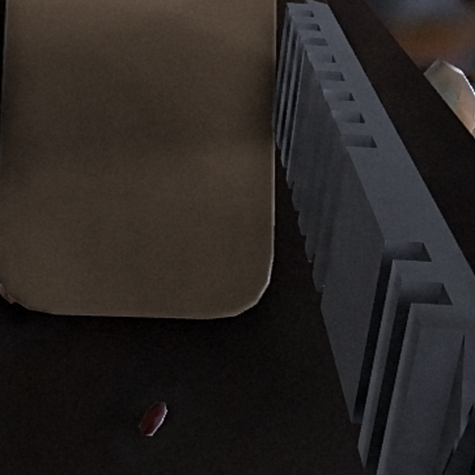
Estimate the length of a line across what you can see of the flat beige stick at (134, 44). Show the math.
Real span ≈ 2.7 cm
Edges: (4, 43), (275, 46)
Apparent span = √((275 − 4)² + (46 − 43)²) = 271 px
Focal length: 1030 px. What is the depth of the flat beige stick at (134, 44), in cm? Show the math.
Distance from the camera = focal length × real span / apparent span = 1030 × 2.7 / 271 = 10.3 cm
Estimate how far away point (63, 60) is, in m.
0.100
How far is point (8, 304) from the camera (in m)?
0.102
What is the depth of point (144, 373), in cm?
10.0
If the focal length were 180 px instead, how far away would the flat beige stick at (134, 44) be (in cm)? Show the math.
Distance from the camera = focal length × real span / apparent span = 180 × 2.7 / 271 = 1.8 cm
